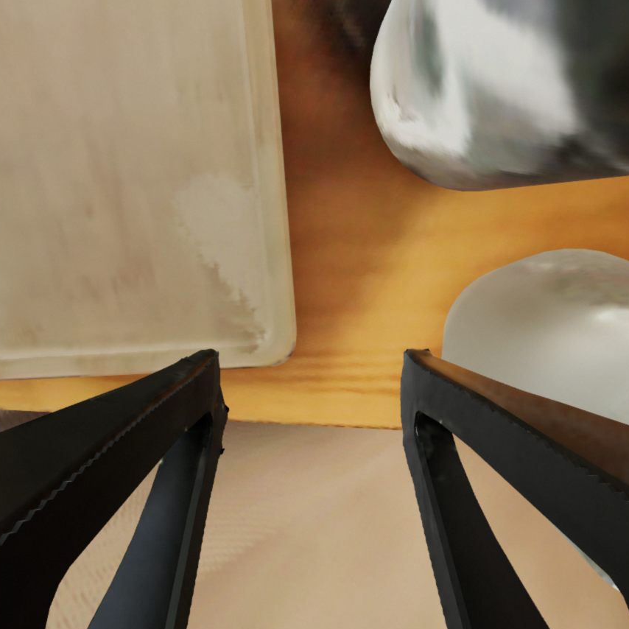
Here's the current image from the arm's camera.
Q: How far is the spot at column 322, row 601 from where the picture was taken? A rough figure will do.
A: It's 22 cm away.
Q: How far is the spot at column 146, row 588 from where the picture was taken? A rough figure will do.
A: It's 6 cm away.
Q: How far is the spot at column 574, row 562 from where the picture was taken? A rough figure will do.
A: It's 23 cm away.
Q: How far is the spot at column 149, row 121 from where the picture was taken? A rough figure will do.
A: It's 18 cm away.
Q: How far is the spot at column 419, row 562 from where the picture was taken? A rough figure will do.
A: It's 24 cm away.
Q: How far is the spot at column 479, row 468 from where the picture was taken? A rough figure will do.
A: It's 29 cm away.
